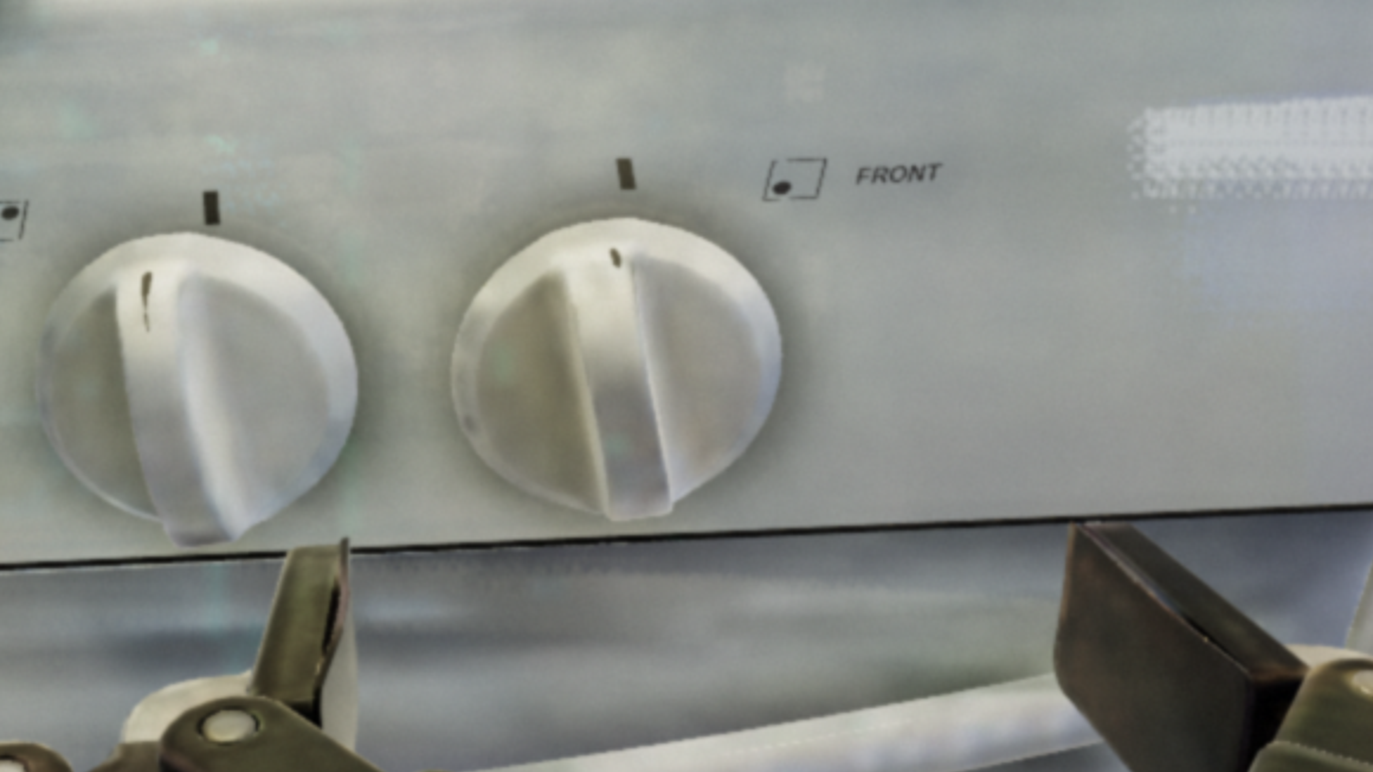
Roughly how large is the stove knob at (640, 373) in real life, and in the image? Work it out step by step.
Physical size ≈ 5.7 cm
Edges: (464, 315), (766, 415)
Apparent size = √((766 - 464)² + (415 - 315)²) = 318 px
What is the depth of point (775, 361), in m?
0.23
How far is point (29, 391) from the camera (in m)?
0.25
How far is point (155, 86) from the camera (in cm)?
23.2
